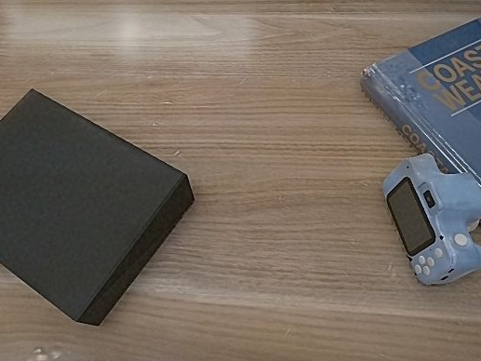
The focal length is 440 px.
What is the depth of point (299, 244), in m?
0.331
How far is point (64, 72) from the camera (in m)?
0.422
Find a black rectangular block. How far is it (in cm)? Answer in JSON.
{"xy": [60, 200], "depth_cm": 32.5}
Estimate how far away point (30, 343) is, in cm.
30.3
